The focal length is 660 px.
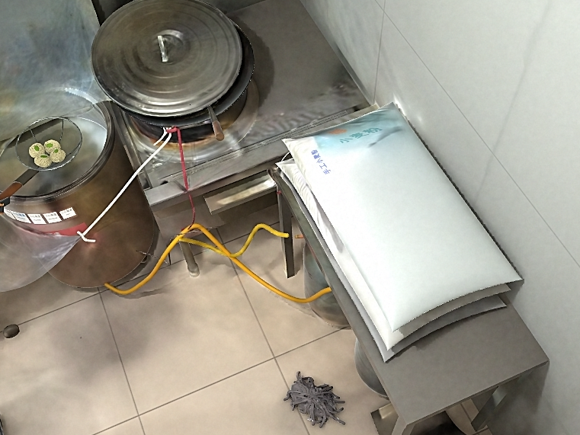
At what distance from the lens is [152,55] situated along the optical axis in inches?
90.34

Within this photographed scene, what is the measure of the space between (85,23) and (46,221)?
72.4 centimetres

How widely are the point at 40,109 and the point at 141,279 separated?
88.1 centimetres

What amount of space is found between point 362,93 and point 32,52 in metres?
1.223

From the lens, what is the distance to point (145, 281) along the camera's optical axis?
8.836ft

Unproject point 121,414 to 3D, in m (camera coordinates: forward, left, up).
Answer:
(2.653, 0.682, -0.799)

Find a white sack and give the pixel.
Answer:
(411,266)

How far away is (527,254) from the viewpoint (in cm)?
181.5

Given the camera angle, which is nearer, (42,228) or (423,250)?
(423,250)

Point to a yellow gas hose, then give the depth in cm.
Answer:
(206, 231), 249.6 cm

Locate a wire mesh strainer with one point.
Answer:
[65,130]

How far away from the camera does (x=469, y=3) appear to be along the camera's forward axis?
5.350 ft

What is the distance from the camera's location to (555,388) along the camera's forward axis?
194.7 centimetres

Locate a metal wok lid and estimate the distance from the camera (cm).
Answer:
(184, 60), 229.2 cm

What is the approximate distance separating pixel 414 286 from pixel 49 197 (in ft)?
4.176

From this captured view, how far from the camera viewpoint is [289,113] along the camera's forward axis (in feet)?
8.146

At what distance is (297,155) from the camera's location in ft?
6.905

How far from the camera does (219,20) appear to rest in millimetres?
2397

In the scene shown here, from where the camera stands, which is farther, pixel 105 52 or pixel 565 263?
pixel 105 52

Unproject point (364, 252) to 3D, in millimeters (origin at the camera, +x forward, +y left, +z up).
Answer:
(1878, -210, -99)

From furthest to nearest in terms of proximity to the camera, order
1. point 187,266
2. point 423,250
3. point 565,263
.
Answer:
point 187,266 → point 423,250 → point 565,263
